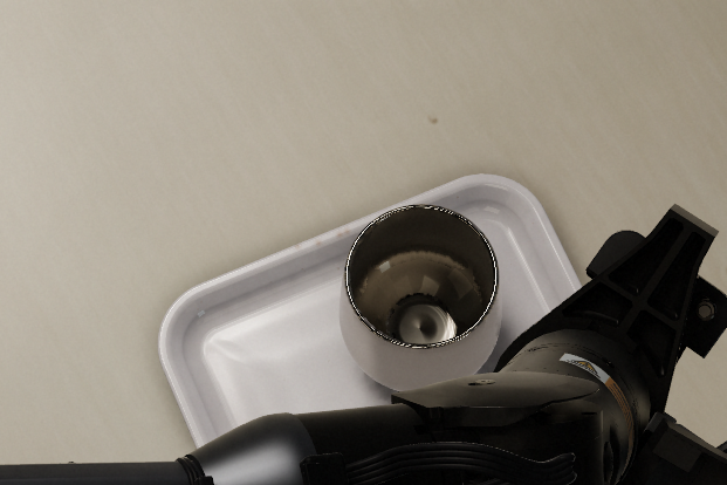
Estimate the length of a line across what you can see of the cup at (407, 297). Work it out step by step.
Physical size ≈ 7.2 cm
Endpoints: (339, 297), (501, 297)
Apparent size = 501 − 339 = 162 px
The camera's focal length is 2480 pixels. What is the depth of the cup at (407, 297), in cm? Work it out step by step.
Distance from the camera = focal length × physical size ÷ apparent size = 2480 × 7.2 ÷ 162 = 110.2 cm
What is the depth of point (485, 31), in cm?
121.8
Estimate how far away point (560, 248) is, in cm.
116.5
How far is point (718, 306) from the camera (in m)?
0.93
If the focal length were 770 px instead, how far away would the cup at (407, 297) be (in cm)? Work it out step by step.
Distance from the camera = focal length × physical size ÷ apparent size = 770 × 7.2 ÷ 162 = 34.2 cm
